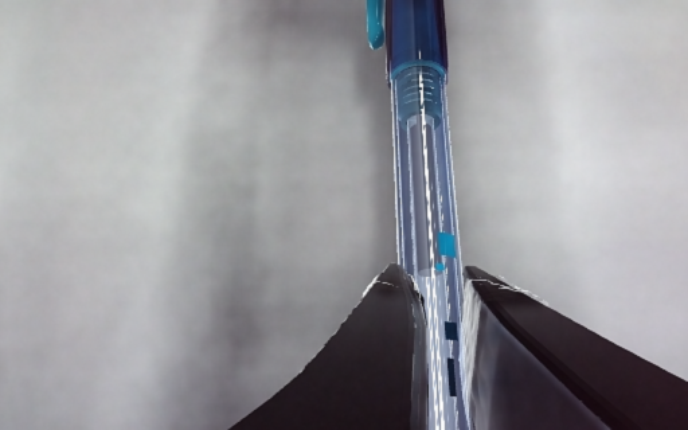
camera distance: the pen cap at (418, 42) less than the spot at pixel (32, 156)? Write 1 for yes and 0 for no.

1

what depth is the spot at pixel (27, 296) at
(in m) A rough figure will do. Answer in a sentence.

Relative to the camera, the spot at pixel (27, 296) sits at a depth of 0.13 metres.

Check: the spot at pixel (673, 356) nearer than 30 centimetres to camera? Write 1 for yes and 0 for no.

1

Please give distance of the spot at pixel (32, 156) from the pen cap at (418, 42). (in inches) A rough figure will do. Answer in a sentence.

The Euclidean distance from the spot at pixel (32, 156) to the pen cap at (418, 42) measures 4 inches.

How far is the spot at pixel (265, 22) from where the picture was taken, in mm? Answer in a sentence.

The spot at pixel (265, 22) appears at a camera distance of 165 millimetres.

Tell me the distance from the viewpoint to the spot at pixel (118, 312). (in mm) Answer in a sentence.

The spot at pixel (118, 312) is at a depth of 129 millimetres.

